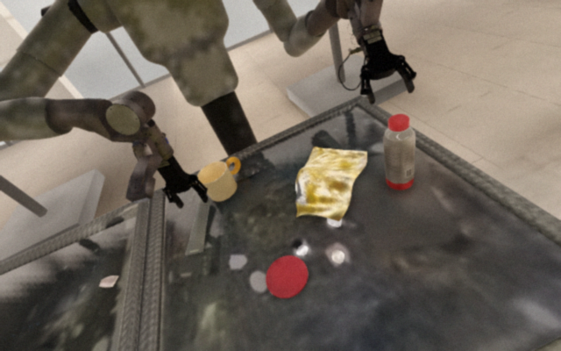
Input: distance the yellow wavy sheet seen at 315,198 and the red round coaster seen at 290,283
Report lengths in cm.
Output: 21.2
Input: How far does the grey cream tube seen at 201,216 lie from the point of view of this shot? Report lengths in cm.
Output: 71.3
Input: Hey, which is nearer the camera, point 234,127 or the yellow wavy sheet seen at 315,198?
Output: yellow wavy sheet seen at 315,198
